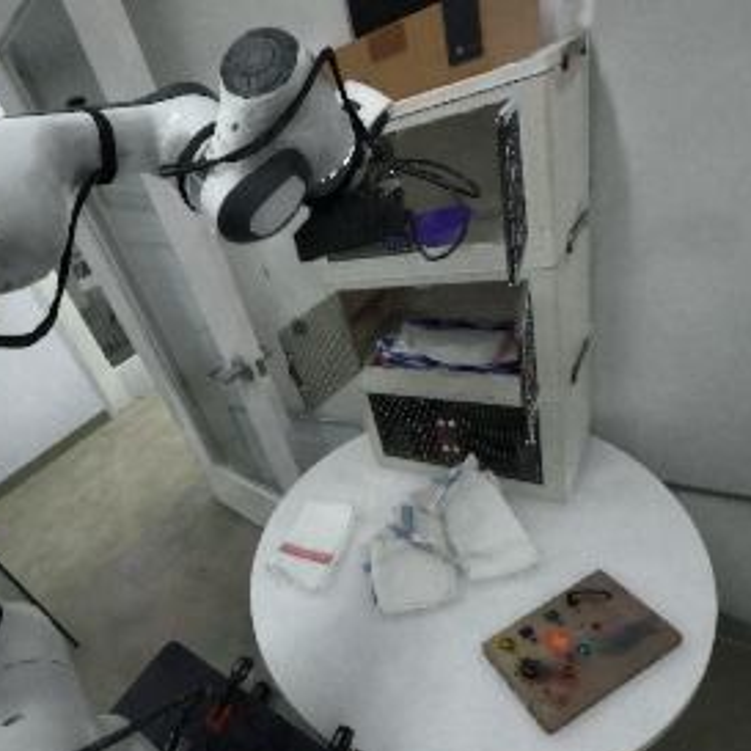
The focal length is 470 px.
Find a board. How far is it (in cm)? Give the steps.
Pixel: (543, 650)
Edges: (512, 692), (641, 602)
Apparent span = √((641 - 512)² + (692 - 602)²) = 157 px
Actual span ≈ 26.5 cm
Depth = focal length · actual span / apparent span = 470 · 26.5 / 157 = 79.3 cm
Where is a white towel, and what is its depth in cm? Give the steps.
Pixel: (477, 499)
Edges: (453, 541), (508, 505)
Apparent span = √((508 - 453)² + (541 - 505)²) = 66 px
Actual span ≈ 13.4 cm
Depth = focal length · actual span / apparent span = 470 · 13.4 / 66 = 95.4 cm
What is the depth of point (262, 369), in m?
1.39
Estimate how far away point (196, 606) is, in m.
2.00
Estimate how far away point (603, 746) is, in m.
0.65
